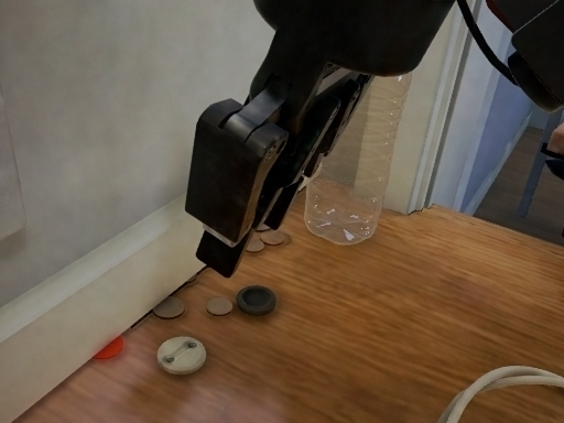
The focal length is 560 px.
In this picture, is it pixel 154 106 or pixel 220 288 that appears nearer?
pixel 154 106

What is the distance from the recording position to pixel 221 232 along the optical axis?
230 millimetres

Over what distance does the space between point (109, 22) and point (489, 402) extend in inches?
11.61

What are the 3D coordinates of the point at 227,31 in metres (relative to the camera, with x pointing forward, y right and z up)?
(0.373, -0.036, 0.120)

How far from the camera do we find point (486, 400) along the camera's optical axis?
327 mm

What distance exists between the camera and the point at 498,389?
335 mm

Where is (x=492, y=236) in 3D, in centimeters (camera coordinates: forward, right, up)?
(48.4, 18.2, -2.1)

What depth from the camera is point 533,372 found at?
239mm

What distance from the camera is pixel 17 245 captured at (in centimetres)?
27.5

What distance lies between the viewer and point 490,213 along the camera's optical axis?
2.041m

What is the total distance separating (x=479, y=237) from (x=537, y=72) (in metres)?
0.348

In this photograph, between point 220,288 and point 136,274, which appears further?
point 220,288

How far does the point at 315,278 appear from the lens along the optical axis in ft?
1.350

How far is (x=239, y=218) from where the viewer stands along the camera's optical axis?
0.217 m

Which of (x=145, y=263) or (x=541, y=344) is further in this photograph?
(x=541, y=344)

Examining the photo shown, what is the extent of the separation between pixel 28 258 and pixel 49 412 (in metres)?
0.082

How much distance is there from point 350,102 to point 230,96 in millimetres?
166

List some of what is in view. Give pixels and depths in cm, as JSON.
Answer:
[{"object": "white oval disc", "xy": [190, 356], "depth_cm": 32.9}, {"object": "small dark round cap", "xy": [250, 304], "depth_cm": 37.4}, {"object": "plain coin", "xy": [163, 308], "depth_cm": 36.5}, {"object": "orange chip", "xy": [106, 354], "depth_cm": 32.8}]
